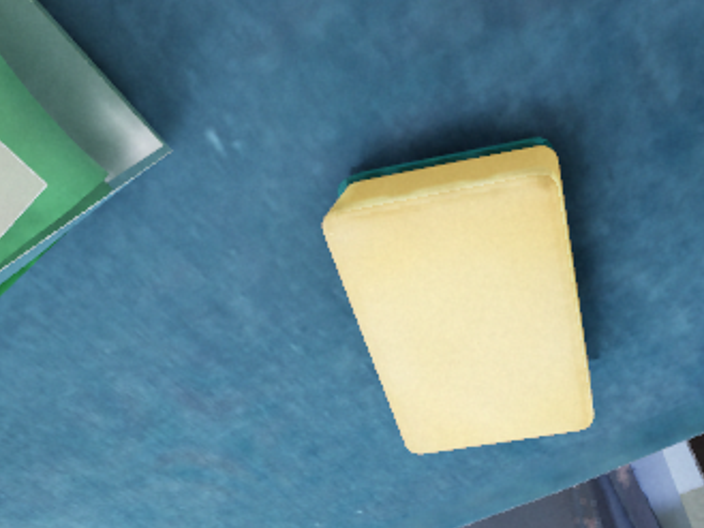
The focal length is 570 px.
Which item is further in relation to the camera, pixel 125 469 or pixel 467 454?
pixel 125 469

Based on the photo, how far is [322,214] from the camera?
21.2cm

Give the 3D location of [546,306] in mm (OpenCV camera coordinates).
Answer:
(64, 14, 178)

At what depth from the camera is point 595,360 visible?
0.750 ft

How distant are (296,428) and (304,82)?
15.9cm

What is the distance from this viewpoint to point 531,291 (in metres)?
0.18

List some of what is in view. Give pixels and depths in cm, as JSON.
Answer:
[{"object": "yellow sponge", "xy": [450, 304], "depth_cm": 18.3}]

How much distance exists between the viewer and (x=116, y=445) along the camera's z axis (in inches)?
11.59

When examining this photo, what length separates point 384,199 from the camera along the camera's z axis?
0.562 feet

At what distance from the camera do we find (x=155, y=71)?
19.4 cm

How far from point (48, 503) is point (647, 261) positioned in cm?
30.7

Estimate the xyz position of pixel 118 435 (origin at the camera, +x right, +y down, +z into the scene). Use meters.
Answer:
(-0.101, 0.076, 0.290)

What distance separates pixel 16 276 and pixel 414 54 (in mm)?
125

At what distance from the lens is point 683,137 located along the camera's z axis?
17.3 centimetres

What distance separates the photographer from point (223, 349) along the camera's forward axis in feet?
0.83

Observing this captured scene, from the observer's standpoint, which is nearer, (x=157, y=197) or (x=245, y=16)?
(x=245, y=16)

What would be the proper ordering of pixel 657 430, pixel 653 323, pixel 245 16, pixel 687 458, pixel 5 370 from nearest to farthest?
1. pixel 245 16
2. pixel 653 323
3. pixel 657 430
4. pixel 5 370
5. pixel 687 458

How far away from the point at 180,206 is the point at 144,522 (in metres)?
0.19
